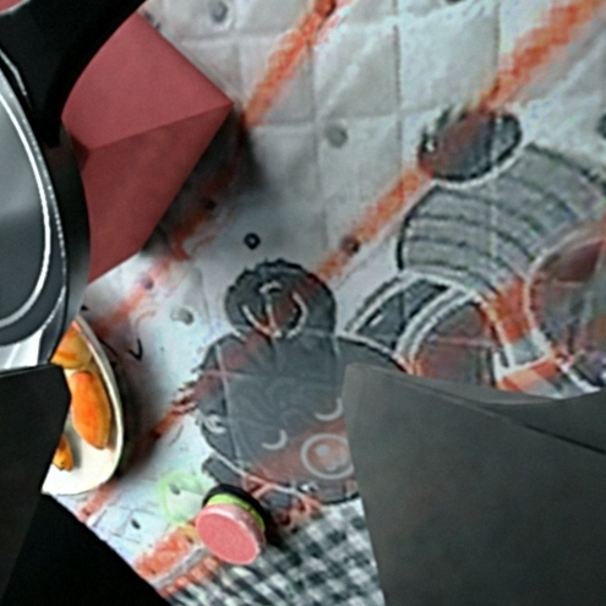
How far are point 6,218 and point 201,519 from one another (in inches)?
8.96

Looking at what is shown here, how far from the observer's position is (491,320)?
0.24m

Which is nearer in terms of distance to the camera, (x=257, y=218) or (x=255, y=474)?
(x=257, y=218)

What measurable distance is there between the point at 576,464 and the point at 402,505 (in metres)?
0.04

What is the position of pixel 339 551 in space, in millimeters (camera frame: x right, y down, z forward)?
(22, 153, 338)

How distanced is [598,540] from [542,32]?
0.645ft

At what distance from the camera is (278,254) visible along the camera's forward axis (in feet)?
0.86

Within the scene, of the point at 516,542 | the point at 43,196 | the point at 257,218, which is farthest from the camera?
the point at 257,218

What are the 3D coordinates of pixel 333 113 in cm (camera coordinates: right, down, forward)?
(1.1, -7.5, 22.7)

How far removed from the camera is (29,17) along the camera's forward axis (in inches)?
4.66

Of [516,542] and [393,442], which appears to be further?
[393,442]

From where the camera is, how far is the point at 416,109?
217mm

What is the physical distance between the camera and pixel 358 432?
10.8 centimetres

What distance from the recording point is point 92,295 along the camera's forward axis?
1.033 feet

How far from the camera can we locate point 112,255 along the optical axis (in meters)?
0.25

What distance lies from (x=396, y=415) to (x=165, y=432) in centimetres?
28.8

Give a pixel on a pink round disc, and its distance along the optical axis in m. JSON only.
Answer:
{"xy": [219, 528], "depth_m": 0.327}

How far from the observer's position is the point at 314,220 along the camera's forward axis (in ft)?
0.82
